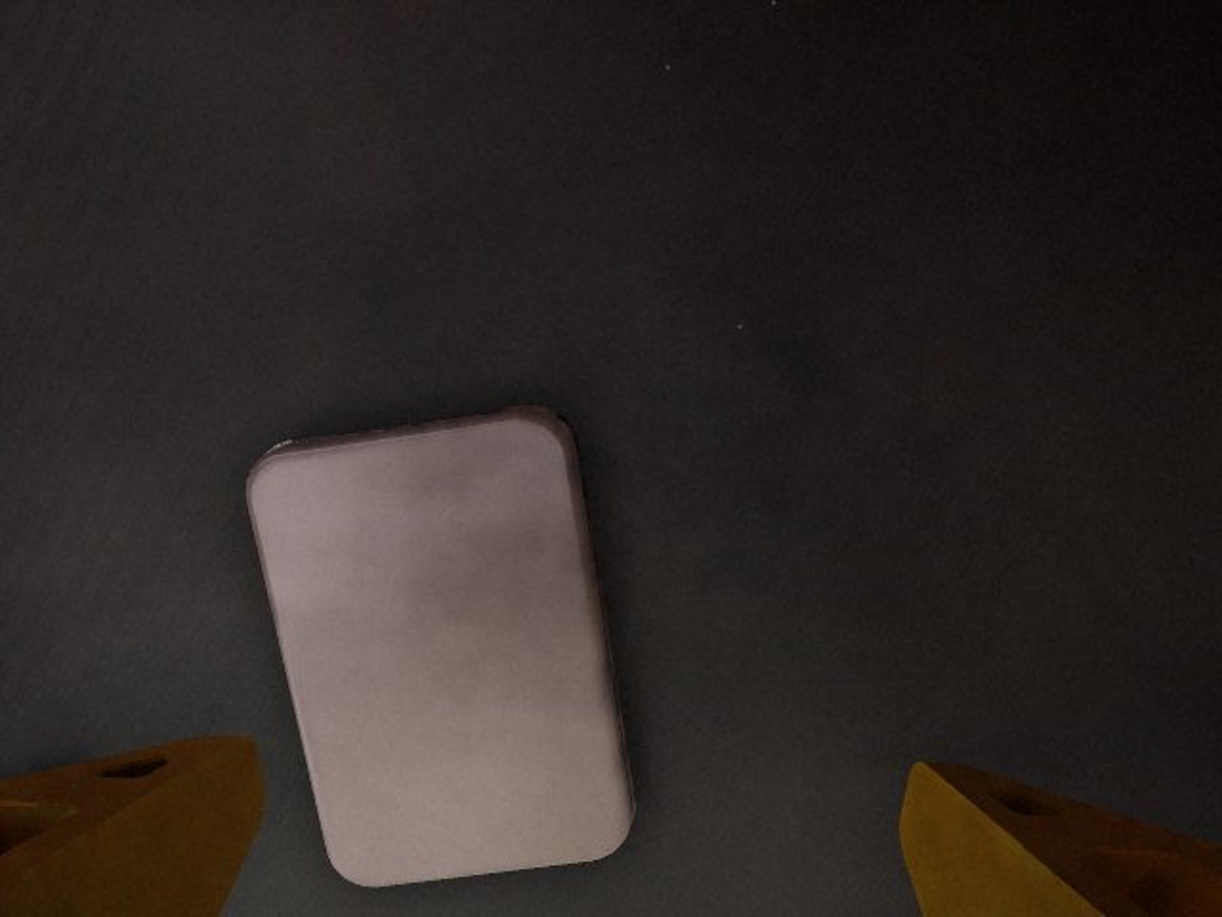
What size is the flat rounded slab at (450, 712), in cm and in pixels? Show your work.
Actual span ~ 8.8 cm
Edge pixels: (406, 422), (476, 874)
Span in the image = sqrt((476 - 406)**2 + (874 - 422)**2) = 457 px
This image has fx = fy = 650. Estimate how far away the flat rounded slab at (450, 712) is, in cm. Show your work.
Depth = focal length * actual span / span in the image = 650 * 8.8 / 457 = 12.5 cm
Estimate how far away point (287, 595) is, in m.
0.118
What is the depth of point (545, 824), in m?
0.124
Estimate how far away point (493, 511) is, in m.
0.115
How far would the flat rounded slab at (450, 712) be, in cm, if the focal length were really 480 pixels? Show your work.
Depth = focal length * actual span / span in the image = 480 * 8.8 / 457 = 9.2 cm
